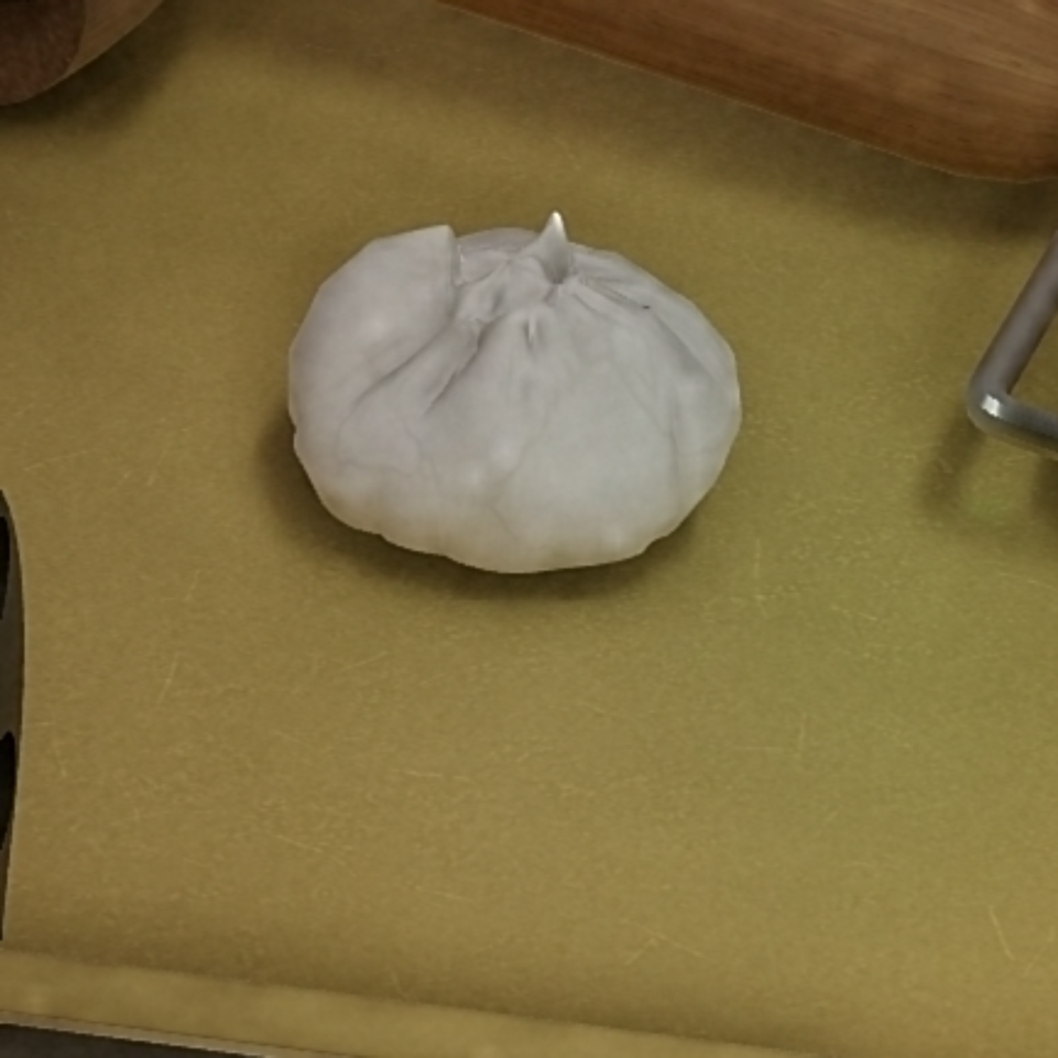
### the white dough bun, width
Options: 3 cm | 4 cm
4 cm

